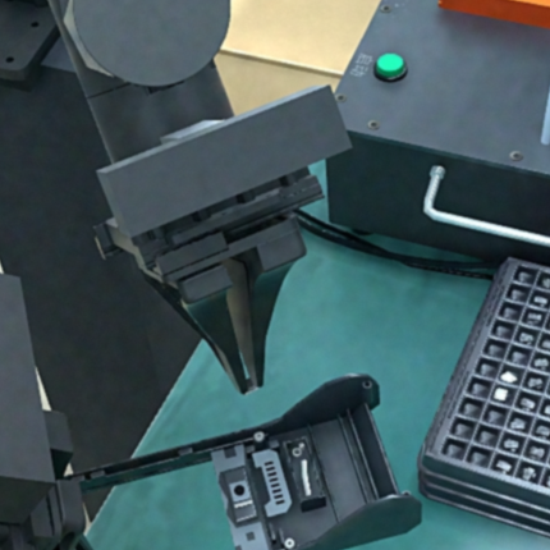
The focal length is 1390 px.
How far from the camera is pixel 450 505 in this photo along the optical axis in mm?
770

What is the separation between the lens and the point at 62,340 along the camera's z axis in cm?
133.2

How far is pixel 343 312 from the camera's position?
34.02 inches

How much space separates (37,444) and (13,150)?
2.292 ft

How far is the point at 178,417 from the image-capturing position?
82.3 cm

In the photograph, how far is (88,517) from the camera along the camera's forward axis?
1619 mm

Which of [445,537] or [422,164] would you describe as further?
[422,164]

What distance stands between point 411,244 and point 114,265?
1.247ft

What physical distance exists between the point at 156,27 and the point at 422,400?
1.237ft

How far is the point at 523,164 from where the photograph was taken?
791 mm

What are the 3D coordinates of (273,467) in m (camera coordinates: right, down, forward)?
(-0.001, 0.091, 0.653)

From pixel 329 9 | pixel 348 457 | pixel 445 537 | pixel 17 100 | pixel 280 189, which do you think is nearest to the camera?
pixel 280 189

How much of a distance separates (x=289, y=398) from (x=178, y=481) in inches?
3.31

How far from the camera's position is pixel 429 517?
0.768 m

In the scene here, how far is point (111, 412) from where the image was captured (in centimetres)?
140.4

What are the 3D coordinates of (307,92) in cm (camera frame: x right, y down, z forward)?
(1.2, -6.8, 51.9)

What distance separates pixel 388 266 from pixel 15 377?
0.442 meters

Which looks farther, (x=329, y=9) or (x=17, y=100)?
(x=329, y=9)

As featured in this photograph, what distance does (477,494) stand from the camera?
756mm

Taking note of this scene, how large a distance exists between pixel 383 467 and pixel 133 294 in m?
0.610

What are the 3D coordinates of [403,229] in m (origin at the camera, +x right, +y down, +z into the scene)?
(0.081, -0.028, 0.871)

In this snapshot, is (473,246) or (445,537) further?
(473,246)

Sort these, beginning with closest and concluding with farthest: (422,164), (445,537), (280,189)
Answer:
(280,189) → (445,537) → (422,164)
